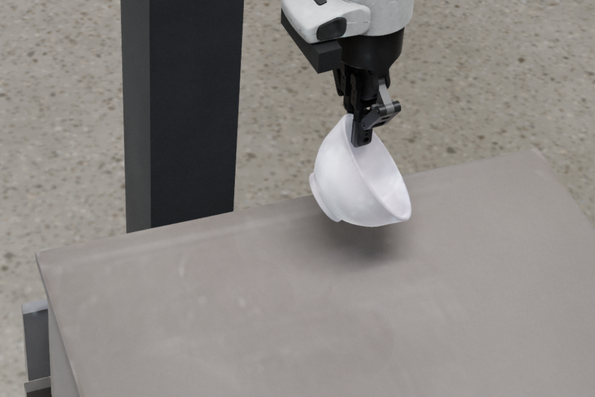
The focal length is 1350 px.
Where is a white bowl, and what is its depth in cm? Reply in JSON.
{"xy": [375, 178], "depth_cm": 149.9}
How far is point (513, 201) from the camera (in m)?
1.58
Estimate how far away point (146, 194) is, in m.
2.13
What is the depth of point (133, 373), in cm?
134.6
